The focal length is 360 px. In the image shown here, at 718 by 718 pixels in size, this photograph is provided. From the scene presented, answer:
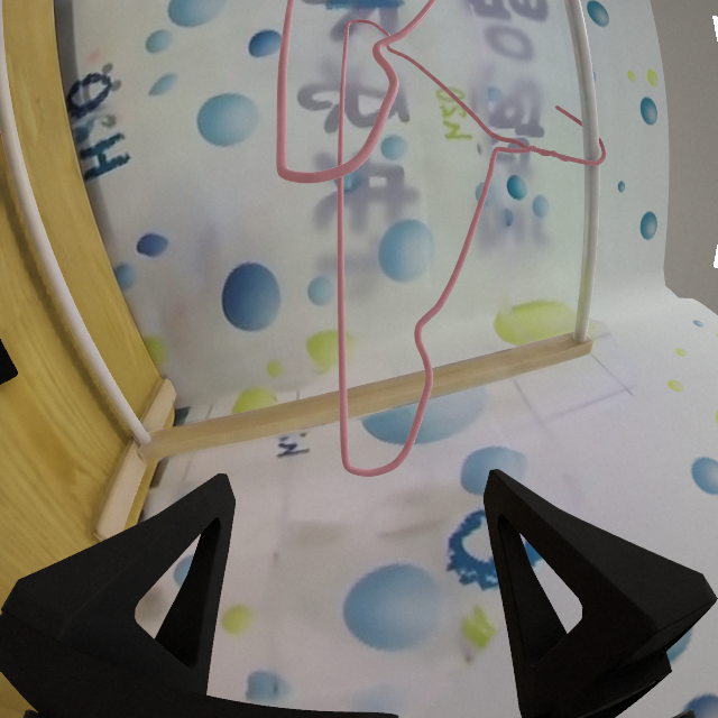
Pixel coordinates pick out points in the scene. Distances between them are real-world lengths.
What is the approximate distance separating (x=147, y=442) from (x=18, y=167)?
0.258 meters

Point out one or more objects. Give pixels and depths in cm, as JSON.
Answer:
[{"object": "pink wire hanger", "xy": [302, 176], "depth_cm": 10.3}]

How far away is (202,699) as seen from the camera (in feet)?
0.095

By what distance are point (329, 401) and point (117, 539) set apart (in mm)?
240

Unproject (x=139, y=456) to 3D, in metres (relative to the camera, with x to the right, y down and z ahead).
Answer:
(-0.199, 0.088, 0.282)

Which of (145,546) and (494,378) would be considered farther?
(494,378)

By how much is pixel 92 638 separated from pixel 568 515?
10.2 cm

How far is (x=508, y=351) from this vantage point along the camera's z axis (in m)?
0.311

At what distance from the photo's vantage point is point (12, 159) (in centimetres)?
14.5

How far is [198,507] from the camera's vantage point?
0.085 metres

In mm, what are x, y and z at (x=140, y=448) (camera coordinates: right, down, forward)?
(-200, 82, 286)

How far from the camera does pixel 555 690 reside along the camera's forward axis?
0.050 metres

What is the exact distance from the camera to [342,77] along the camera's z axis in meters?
0.225

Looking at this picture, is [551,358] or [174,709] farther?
[551,358]

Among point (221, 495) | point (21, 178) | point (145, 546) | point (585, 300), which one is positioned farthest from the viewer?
point (585, 300)

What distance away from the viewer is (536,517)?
7.4 cm

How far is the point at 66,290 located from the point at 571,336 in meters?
0.440

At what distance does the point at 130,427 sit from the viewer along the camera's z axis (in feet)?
0.908
